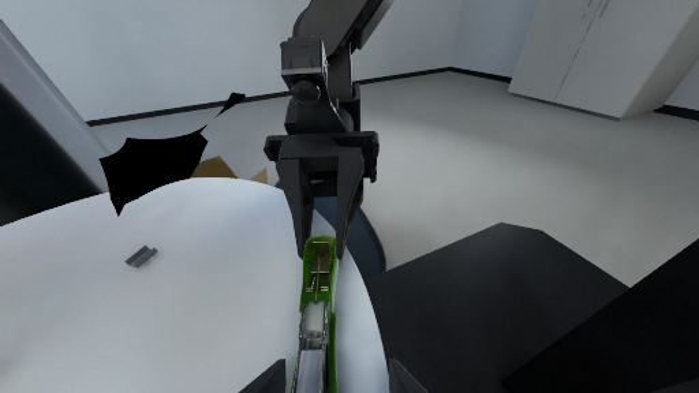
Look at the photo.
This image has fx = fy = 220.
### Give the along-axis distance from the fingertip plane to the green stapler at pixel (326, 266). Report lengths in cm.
7.3

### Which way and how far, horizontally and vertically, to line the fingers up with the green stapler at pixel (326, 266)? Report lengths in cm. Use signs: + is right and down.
(-1.2, -2.1)

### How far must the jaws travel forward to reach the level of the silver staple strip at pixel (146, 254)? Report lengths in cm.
10.6

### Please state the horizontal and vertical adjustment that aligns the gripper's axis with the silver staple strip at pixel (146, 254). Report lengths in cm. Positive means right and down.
(-18.1, -2.0)

